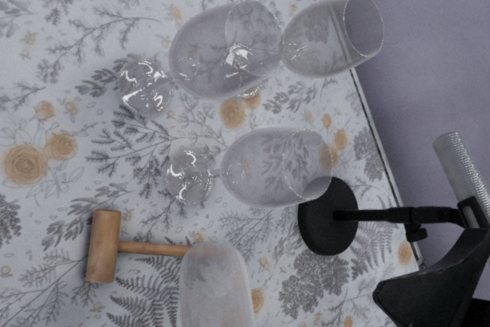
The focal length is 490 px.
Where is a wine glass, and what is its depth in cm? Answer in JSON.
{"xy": [315, 53], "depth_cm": 49.2}
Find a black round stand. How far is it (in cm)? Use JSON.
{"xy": [330, 219], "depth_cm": 69.5}
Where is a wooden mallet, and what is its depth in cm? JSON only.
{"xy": [108, 243], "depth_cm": 49.3}
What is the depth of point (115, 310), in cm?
52.4
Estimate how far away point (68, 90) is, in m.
0.504
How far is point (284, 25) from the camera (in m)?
0.688
